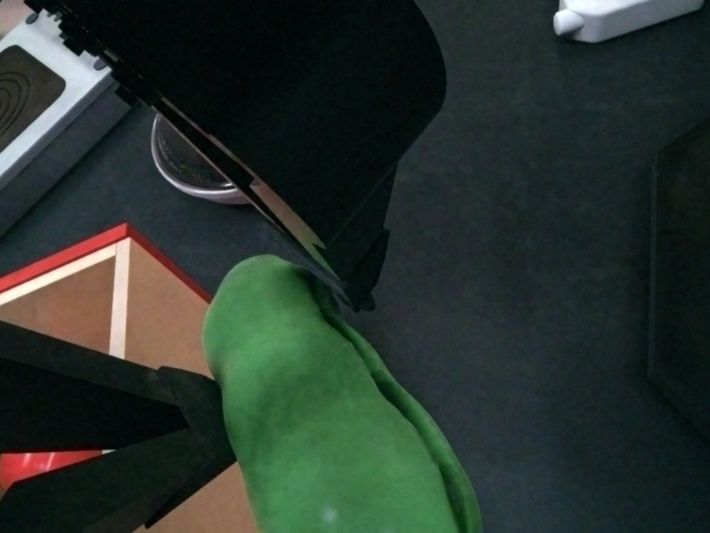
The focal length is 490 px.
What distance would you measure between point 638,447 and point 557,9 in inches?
8.91

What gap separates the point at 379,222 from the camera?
7.9 centimetres

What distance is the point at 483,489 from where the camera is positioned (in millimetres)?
180

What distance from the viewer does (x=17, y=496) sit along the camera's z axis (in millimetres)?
57

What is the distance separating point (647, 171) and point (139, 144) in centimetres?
29.7

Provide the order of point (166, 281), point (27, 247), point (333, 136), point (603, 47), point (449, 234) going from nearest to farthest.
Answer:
point (333, 136) → point (166, 281) → point (449, 234) → point (603, 47) → point (27, 247)

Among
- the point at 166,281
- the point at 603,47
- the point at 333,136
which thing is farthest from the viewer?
the point at 603,47

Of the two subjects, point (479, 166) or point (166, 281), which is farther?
point (479, 166)

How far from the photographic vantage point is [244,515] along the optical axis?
0.551 feet

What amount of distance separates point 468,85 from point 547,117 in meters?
0.047

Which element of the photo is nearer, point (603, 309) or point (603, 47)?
point (603, 309)

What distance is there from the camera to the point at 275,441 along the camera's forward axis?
0.225 ft

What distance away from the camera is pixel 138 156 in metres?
0.325

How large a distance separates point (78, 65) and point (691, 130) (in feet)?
1.178

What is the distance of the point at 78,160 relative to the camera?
33.7 centimetres

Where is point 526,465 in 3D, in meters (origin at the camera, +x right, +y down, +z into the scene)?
(0.061, 0.072, 0.180)

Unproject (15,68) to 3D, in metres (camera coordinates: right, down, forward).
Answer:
(-0.252, -0.147, 0.359)

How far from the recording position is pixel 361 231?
0.241 feet

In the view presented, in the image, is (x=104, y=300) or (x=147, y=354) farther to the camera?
(x=104, y=300)

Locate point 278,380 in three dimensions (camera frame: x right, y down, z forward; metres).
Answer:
(-0.012, 0.018, 0.077)

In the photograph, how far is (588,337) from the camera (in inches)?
7.61

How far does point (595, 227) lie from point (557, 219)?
0.015 m

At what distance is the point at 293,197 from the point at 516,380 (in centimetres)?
17.4
